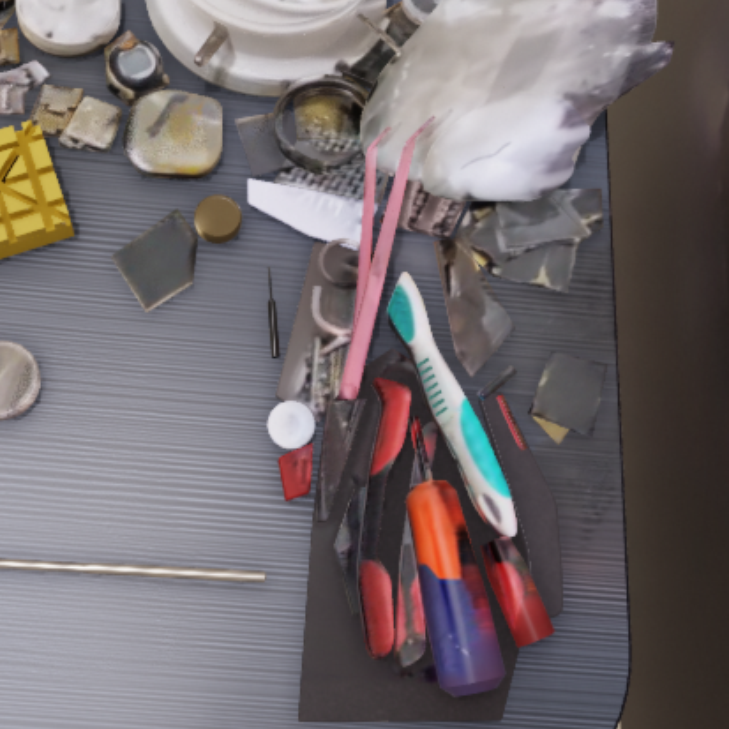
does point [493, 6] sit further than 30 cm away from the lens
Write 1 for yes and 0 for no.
1

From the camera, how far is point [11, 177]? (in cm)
About 46.5 cm.

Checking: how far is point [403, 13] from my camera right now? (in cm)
About 52.6 cm.

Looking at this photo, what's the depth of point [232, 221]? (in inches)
About 19.2 in.

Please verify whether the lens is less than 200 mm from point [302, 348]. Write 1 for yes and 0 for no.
0

